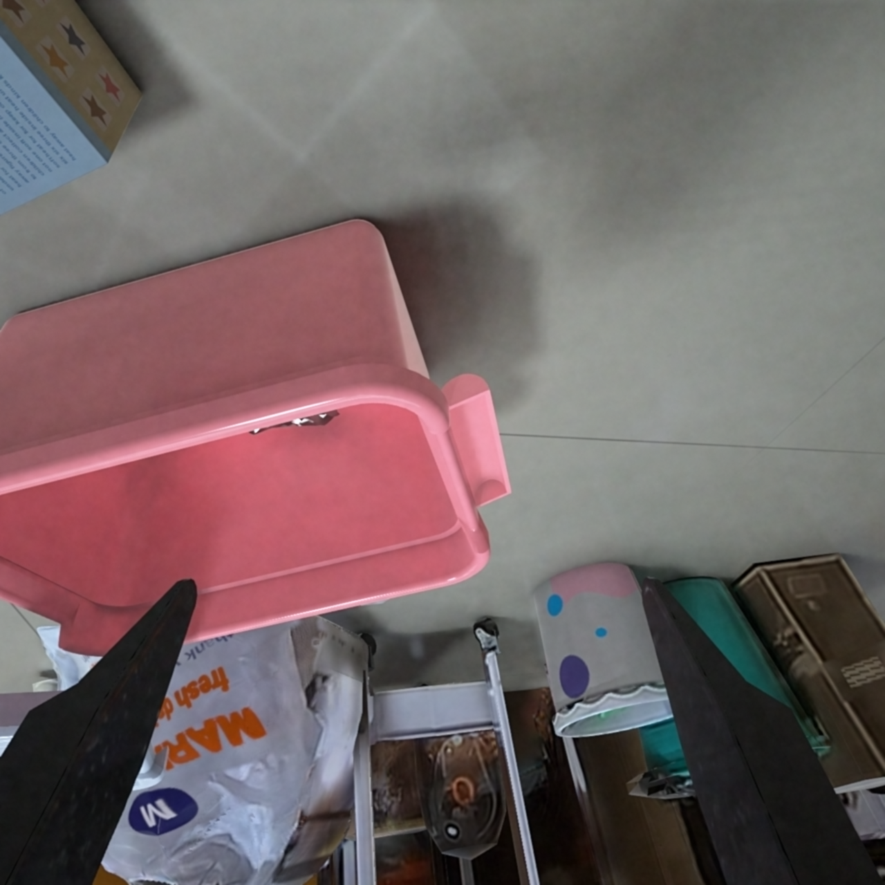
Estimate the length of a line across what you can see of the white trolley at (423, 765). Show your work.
Actual span ~ 20.9 cm
Edges: (354, 776), (513, 751)
Span in pixels = sqrt((513 - 354)**2 + (776 - 751)**2) = 161 px
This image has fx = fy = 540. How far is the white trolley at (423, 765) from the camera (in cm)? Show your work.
Distance = focal length * actual span / span in pixels = 540 * 20.9 / 161 = 70.1 cm
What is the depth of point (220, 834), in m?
0.57
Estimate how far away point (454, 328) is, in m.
0.39
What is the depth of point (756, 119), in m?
0.30
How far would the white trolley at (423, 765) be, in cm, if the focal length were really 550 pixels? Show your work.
Distance = focal length * actual span / span in pixels = 550 * 20.9 / 161 = 71.4 cm
